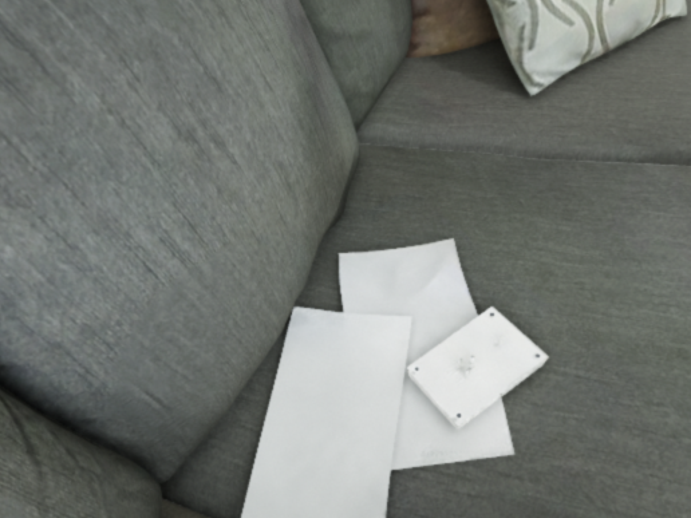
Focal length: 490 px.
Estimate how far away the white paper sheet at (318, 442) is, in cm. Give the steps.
Actual span: about 13.8 cm
Opposite edges: (261, 436), (393, 450)
Span in the image = sqrt((393 - 261)^2 + (450 - 436)^2) = 133 px
Depth = focal length * actual span / span in the image = 490 * 13.8 / 133 = 50.8 cm
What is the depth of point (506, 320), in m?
0.533
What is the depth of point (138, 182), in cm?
38.9
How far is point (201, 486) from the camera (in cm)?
52.3
